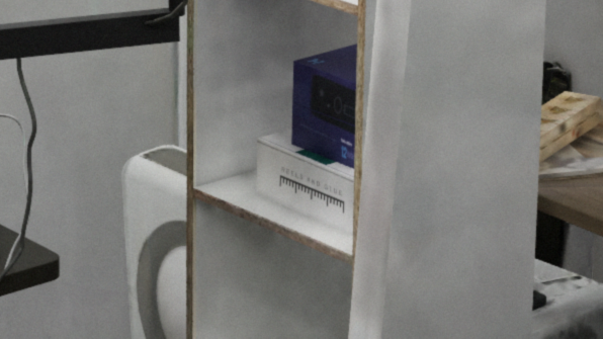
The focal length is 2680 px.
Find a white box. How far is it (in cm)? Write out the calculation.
Location: (302, 180)
Opposite edges: (294, 210), (319, 154)
Apparent size = sqrt((319 - 294)**2 + (210 - 154)**2) = 61 px
Physical size ~ 7.7 cm
Depth = focal length * physical size / apparent size = 2680 * 7.7 / 61 = 338.3 cm
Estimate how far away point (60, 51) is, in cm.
249.7
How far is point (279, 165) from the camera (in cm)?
321.0
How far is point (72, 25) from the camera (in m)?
2.50
